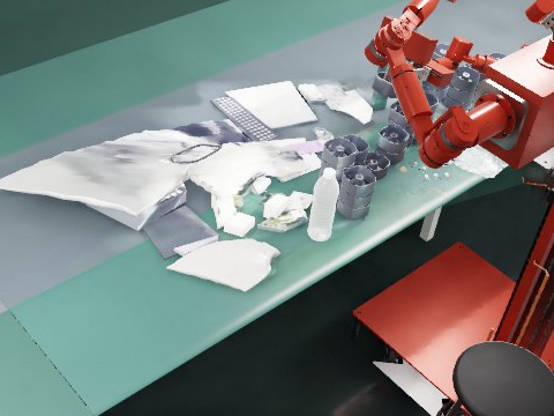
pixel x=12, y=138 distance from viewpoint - 2.49 m
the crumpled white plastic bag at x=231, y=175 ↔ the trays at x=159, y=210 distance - 0.22 m
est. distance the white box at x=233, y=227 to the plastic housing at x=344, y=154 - 0.38 m
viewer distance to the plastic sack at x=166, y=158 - 2.36 m
